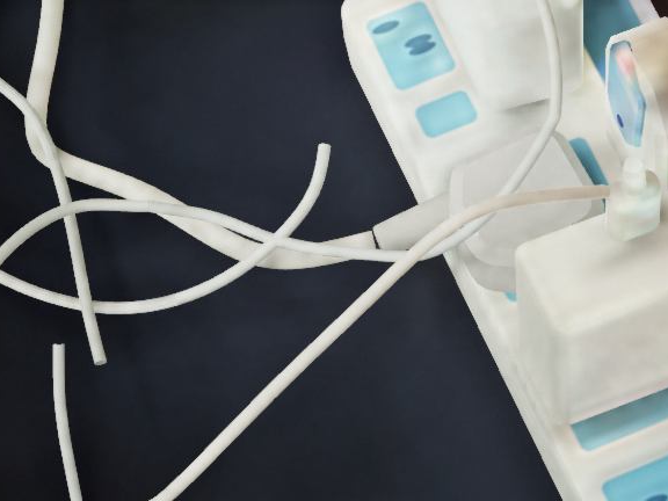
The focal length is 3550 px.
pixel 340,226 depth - 85.7 centimetres
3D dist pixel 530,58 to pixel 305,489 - 11.3 centimetres
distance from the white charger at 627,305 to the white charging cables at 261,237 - 9.7 centimetres
